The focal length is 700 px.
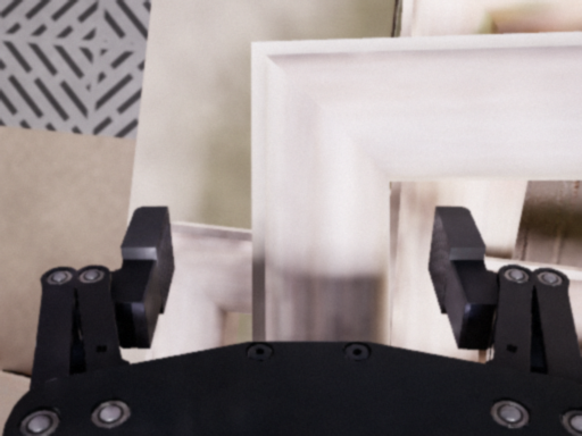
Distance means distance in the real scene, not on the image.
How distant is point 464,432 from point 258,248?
8.6cm

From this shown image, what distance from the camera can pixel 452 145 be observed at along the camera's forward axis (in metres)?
0.16

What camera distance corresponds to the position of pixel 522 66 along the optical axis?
158 millimetres

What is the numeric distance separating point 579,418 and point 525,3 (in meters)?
0.17

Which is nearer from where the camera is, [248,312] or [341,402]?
[341,402]

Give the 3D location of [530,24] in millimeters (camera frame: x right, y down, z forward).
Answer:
(81, -66, 238)

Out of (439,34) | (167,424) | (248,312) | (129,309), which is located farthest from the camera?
(248,312)

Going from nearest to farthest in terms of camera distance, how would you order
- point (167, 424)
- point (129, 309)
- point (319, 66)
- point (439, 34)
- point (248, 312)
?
point (167, 424)
point (129, 309)
point (319, 66)
point (439, 34)
point (248, 312)

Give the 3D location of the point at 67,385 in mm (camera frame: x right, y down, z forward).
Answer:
(-35, 26, 110)

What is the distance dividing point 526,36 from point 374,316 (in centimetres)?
7.6

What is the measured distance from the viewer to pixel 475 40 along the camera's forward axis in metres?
0.17

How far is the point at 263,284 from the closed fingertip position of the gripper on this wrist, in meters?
0.02

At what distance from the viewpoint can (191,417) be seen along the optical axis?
0.10 m

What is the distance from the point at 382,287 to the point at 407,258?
0.261 ft

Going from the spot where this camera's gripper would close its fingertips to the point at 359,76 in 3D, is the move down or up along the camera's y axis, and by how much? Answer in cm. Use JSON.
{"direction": "up", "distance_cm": 3.9}

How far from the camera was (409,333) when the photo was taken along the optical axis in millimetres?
243

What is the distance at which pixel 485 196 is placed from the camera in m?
0.24

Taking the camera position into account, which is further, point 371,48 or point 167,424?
point 371,48

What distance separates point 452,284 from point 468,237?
1.2cm

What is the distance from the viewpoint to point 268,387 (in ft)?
0.36

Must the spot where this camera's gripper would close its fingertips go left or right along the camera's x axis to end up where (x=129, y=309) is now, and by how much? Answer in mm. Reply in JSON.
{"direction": "left", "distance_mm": 35}

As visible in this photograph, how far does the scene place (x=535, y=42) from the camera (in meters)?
0.17

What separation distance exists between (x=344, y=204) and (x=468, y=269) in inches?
1.25

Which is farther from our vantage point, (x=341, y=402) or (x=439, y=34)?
(x=439, y=34)

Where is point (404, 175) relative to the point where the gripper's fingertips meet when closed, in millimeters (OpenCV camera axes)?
(25, -17, 1)

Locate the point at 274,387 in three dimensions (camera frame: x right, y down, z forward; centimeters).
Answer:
(-0.3, 2.7, 11.0)

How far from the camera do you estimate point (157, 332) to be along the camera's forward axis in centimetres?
29.7
